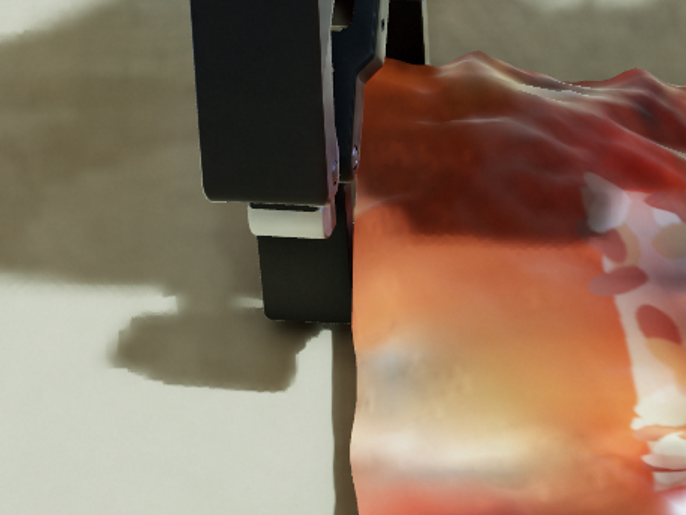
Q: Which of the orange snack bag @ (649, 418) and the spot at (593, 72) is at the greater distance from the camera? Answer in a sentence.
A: It's the spot at (593, 72).
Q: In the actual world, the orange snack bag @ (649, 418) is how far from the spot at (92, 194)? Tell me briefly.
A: roughly 195 mm
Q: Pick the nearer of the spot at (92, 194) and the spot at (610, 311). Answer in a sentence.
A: That's the spot at (610, 311).
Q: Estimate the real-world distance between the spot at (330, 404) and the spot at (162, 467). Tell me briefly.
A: ~41 mm
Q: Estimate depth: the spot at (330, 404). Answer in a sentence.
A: The camera is 602 mm from the spot at (330, 404).
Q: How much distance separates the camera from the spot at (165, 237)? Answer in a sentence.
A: The camera is 666 mm from the spot at (165, 237).
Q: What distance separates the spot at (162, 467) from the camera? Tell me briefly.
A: Somewhere near 585 mm.
